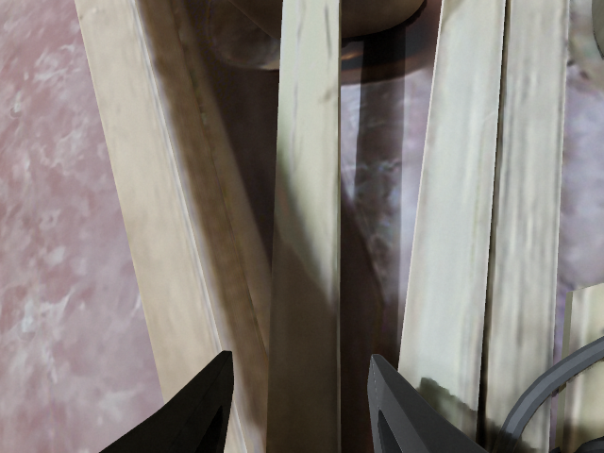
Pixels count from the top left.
### I want to know how far the light wooden slat @ (x=314, y=273) is from the camera.
About 131 millimeters.

### How far forward is the grey drill cord @ (x=528, y=400), measured from the fingertips along where the gripper points?
Close to 21 millimeters.

### How far should the end effector advance along its axis to be level with point (x=279, y=129)?
It's 66 millimeters.

### State the distance between the gripper fingertips and point (x=555, y=239).
roughly 129 millimeters

### Looking at the gripper, is the grey drill cord @ (x=528, y=400) off to its left or its right?
right

